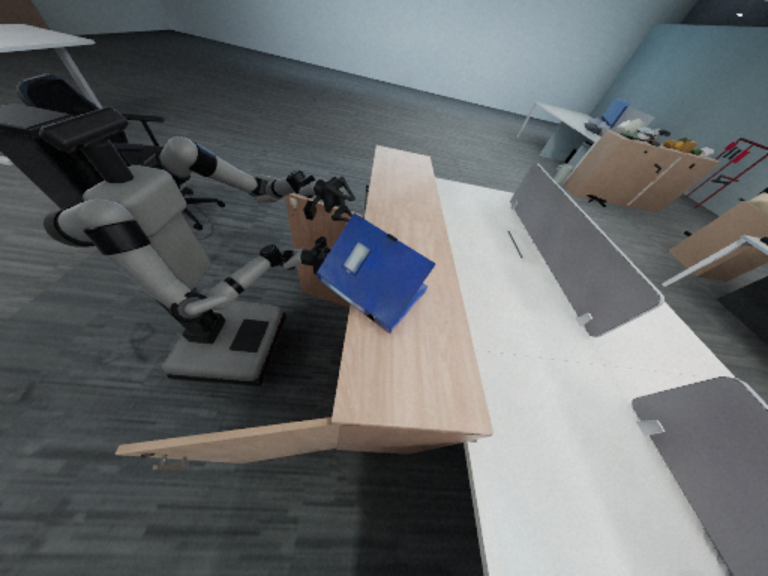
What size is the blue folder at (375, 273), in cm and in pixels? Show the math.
True span ≈ 33.3 cm
Edge pixels: (333, 246), (416, 301)
Span in the image = √((416 - 333)² + (301 - 246)²) = 100 px
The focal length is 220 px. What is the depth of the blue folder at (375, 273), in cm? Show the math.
Depth = focal length × true span / span in the image = 220 × 33.3 / 100 = 73.3 cm
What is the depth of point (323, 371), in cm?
145.3
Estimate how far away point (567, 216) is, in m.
1.216
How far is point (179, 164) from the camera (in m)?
0.700
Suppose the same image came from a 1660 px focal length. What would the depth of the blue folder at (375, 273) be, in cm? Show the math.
Depth = focal length × true span / span in the image = 1660 × 33.3 / 100 = 552.8 cm
